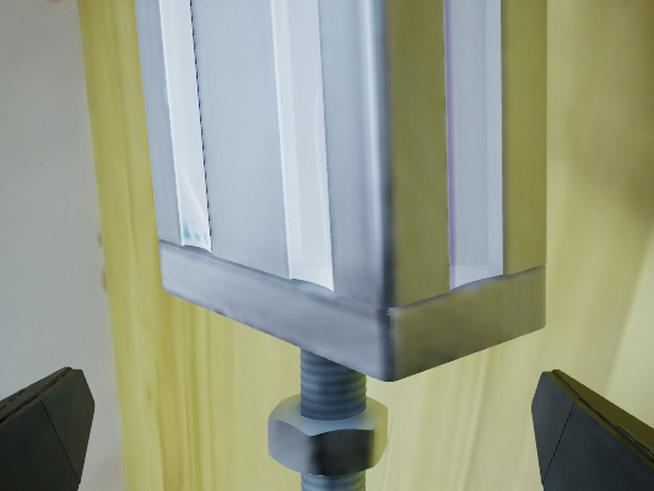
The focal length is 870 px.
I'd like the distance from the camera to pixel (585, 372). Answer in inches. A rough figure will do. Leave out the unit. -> 10
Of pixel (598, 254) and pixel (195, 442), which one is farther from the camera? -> pixel (195, 442)
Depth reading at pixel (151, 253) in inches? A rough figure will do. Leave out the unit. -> 16
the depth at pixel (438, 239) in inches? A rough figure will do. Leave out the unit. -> 4
